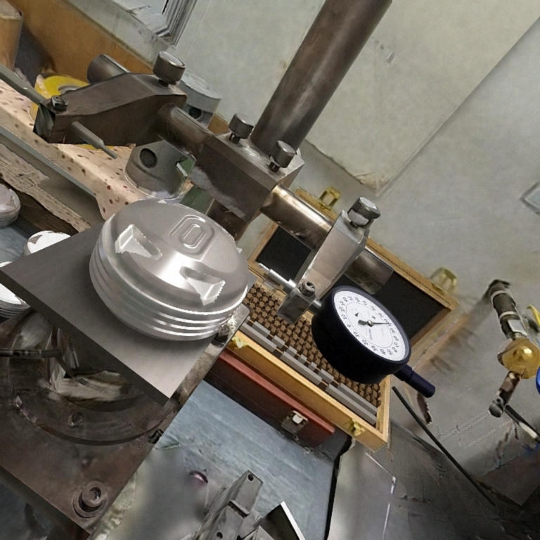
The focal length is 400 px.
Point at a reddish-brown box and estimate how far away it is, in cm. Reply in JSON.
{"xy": [308, 418], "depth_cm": 62.3}
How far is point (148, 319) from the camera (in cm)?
18.5
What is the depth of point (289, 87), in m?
0.30
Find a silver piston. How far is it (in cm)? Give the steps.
Pixel: (172, 266)
Edges: (98, 236), (239, 306)
Size in the image = √((239 − 98)² + (306 − 236)²) = 157 px
True size ≈ 7.7 cm
Distance from the camera = focal length × true size / size in the image = 400 × 7.7 / 157 = 19.6 cm
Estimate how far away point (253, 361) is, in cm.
62.0
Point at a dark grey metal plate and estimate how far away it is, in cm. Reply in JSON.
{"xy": [49, 277], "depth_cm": 19.6}
